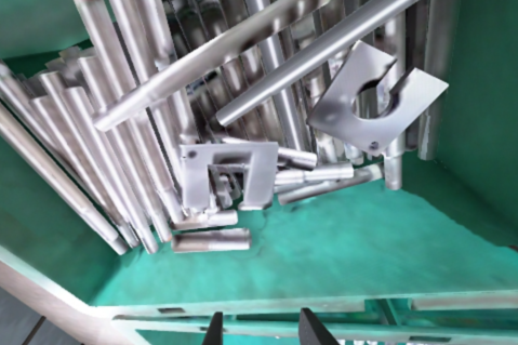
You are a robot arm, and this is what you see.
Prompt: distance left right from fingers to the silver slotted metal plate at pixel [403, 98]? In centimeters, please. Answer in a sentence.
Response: The side-to-side move that centers the gripper on the silver slotted metal plate at pixel [403, 98] is 7.3cm right.

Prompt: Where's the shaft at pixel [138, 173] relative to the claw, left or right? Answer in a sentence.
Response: To center on the shaft at pixel [138, 173], the arm must translate left.

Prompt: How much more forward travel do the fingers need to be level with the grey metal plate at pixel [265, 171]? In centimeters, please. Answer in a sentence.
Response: Moving straight along its axis, the tool tip reaches the level of the grey metal plate at pixel [265, 171] after 6.0cm.

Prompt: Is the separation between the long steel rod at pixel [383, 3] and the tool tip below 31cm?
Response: yes

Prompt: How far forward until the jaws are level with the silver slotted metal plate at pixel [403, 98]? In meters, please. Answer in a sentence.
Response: Only counting the approach direction, the silver slotted metal plate at pixel [403, 98] is forward of the fingertip plane by 0.049m.

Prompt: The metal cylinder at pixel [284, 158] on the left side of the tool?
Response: no

